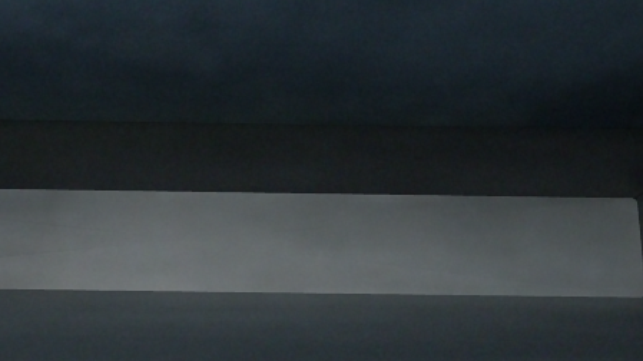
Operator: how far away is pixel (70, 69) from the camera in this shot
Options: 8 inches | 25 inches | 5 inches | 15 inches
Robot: 5 inches
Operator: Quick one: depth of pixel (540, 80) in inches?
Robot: 5 inches.
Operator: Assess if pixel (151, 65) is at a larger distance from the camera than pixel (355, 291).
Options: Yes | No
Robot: No
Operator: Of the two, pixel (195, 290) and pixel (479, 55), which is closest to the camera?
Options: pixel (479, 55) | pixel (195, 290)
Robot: pixel (479, 55)
